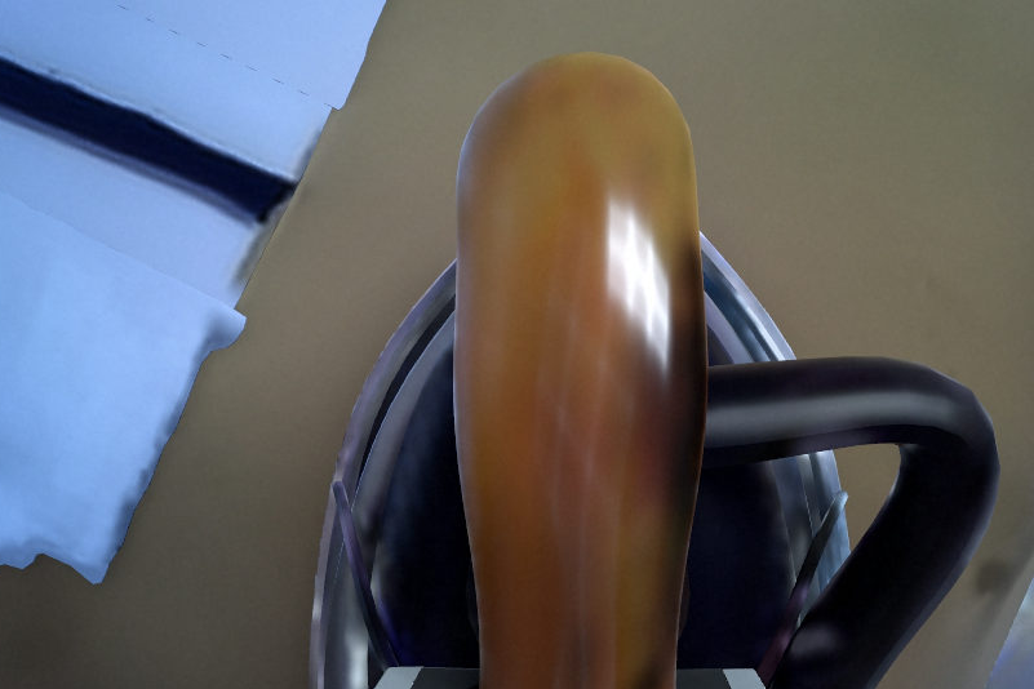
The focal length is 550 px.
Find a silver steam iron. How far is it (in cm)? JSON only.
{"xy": [612, 496], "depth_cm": 5.8}
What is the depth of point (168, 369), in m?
0.208
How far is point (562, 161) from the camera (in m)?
0.063
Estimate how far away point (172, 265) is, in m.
0.208
